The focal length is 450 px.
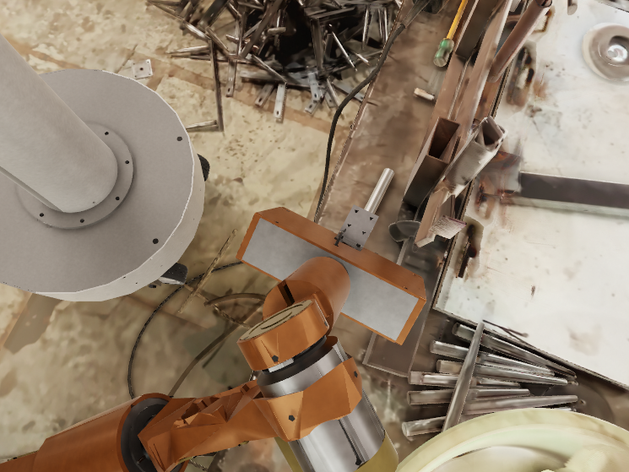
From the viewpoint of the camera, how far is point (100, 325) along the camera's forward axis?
48.88 inches

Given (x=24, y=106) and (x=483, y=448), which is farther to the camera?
(x=24, y=106)

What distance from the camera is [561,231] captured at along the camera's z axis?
23.57 inches

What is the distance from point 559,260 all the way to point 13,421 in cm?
133.6

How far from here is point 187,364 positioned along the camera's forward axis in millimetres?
1230

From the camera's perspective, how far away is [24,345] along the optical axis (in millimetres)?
1215

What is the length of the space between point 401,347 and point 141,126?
32.27 inches

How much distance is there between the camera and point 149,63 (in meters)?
1.45

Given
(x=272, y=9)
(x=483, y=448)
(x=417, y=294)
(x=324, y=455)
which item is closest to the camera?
(x=324, y=455)

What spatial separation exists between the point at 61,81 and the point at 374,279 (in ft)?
3.38

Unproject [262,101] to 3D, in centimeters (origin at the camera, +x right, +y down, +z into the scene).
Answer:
(-16.6, -43.3, 144.0)

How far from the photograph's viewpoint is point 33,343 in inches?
47.97

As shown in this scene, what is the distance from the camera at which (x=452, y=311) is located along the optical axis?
0.56m

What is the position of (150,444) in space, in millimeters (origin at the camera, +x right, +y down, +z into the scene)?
(-95, 121, 257)

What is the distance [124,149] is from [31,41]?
2.609 feet

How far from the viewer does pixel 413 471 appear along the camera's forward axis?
402mm

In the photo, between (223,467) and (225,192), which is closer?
(223,467)
